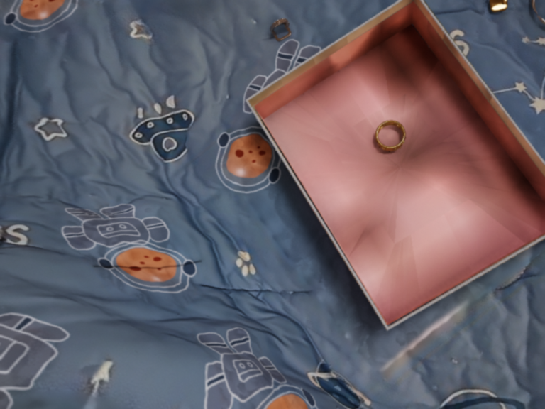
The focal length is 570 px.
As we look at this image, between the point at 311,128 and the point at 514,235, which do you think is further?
the point at 311,128

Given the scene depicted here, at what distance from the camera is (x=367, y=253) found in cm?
44.7

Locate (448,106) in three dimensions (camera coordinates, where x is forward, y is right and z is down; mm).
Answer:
(452, 140, -78)

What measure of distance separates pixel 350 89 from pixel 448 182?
0.363ft

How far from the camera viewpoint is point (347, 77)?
47.3 cm

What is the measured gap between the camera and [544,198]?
41.9cm

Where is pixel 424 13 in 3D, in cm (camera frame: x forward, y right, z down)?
(42.7, 11.4, -14.4)

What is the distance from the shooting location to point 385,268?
44.2 cm

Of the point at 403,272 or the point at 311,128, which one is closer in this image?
the point at 403,272

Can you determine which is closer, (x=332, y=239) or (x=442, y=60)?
(x=332, y=239)

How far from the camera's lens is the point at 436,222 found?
0.439 m

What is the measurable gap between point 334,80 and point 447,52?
93 mm

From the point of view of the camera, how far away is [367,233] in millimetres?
449

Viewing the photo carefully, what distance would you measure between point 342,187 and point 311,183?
0.025 meters

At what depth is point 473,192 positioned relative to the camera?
437mm

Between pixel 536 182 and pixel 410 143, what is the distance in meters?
0.097

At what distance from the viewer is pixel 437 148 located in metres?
0.448
